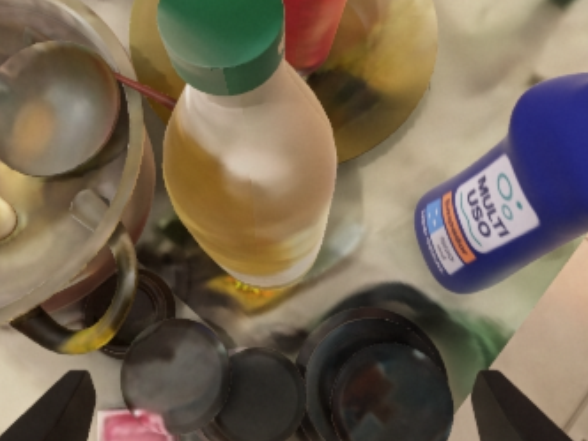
- How far left or right of the fingertips is the large dark disc at [381, 381], in cm?
- Right: 6.3 centimetres.
- How far must the arm move sideways so the gripper is aligned with the yellow bottle at [236, 181], in cm?
- Left: 1.6 centimetres.
- how far do the fingers have to go forward to get to the small dark disc at [185, 358]
Measure in cm.
- 14.9 centimetres.
- how far is the large dark disc at [381, 381] in front of gripper along the direction its pointing
Measure in cm.
- 13.8 centimetres.
- How far forward, along the gripper's axis, is the yellow bottle at [236, 181] from the tips of the jaws, in cm?
- 7.4 centimetres.
